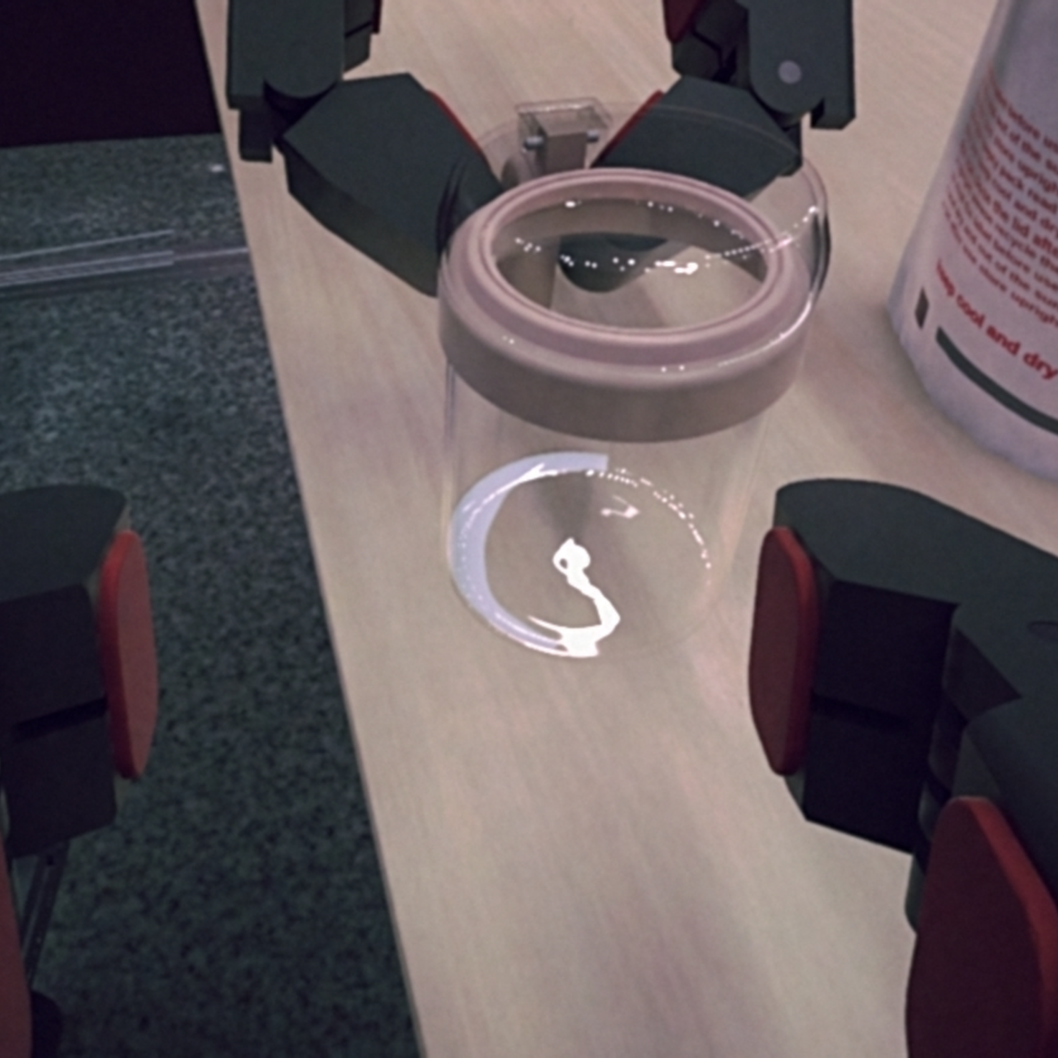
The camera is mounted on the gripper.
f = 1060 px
The physical length of the clear glass jar located at (582, 470) comes to roughly 5.0 inches.
To fit around the clear glass jar located at (582, 470), the fingers should spread 2.8 inches.
